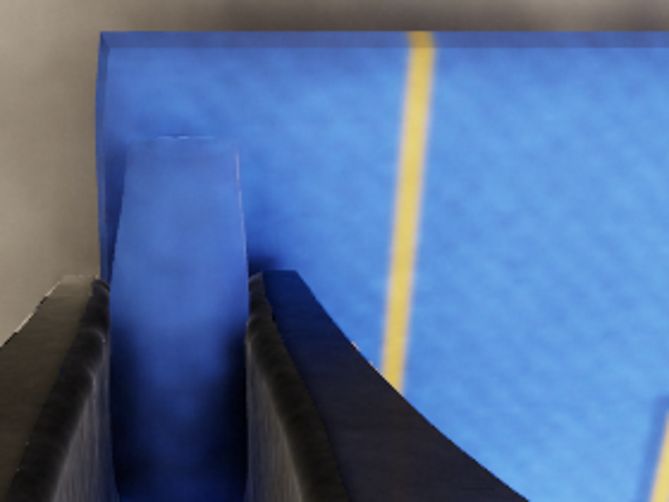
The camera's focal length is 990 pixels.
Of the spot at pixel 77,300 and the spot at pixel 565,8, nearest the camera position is the spot at pixel 77,300.
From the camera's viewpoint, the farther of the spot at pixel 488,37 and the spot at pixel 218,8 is the spot at pixel 218,8.
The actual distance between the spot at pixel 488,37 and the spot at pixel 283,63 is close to 2.1cm.
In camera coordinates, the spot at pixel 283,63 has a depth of 9.3cm.
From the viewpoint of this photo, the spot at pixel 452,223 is 10.5cm away.
